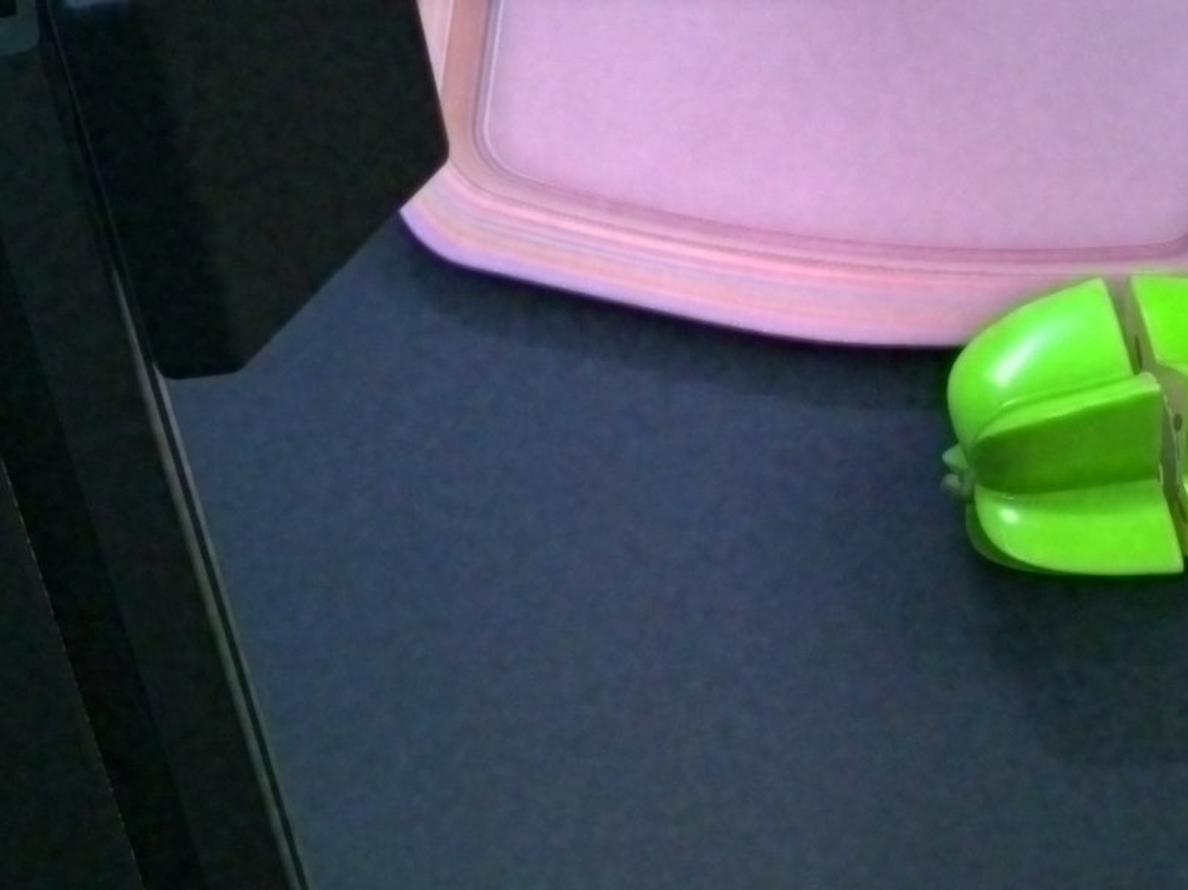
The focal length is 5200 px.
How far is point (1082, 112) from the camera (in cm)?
87.0
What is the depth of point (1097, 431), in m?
0.807
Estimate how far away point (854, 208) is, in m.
0.866
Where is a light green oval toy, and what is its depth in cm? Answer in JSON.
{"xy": [1062, 405], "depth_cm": 80.6}
